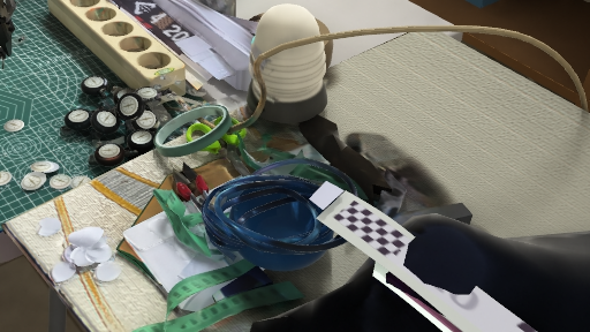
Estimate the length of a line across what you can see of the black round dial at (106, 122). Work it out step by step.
Real span ~ 3.2 cm
Edges: (92, 126), (119, 120)
Apparent span = sqrt((119 - 92)**2 + (126 - 120)**2) = 28 px
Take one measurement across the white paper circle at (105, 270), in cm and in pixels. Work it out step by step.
Real span ~ 2.2 cm
Edges: (95, 270), (120, 270)
Apparent span = 120 - 95 = 25 px
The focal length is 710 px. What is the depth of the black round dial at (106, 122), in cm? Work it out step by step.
Distance from the camera = focal length * real span / apparent span = 710 * 3.2 / 28 = 81.1 cm
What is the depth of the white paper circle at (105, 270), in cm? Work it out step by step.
Distance from the camera = focal length * real span / apparent span = 710 * 2.2 / 25 = 62.5 cm
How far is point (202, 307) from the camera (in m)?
0.613
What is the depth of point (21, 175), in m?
0.753
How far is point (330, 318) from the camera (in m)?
0.549
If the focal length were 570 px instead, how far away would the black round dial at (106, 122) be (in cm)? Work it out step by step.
Distance from the camera = focal length * real span / apparent span = 570 * 3.2 / 28 = 65.1 cm
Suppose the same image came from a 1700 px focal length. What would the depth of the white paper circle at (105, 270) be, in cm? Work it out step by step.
Distance from the camera = focal length * real span / apparent span = 1700 * 2.2 / 25 = 149.6 cm
